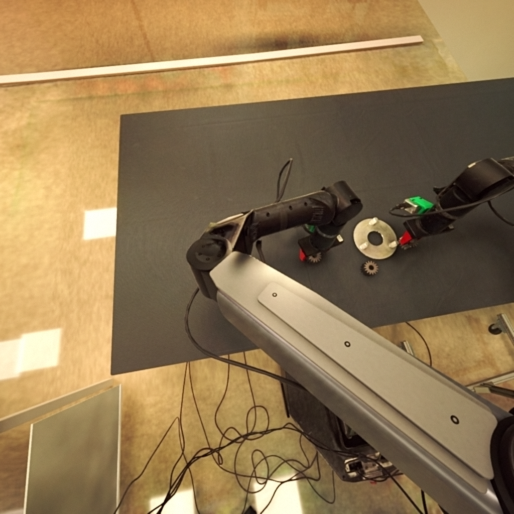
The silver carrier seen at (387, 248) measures 13.7 centimeters across.
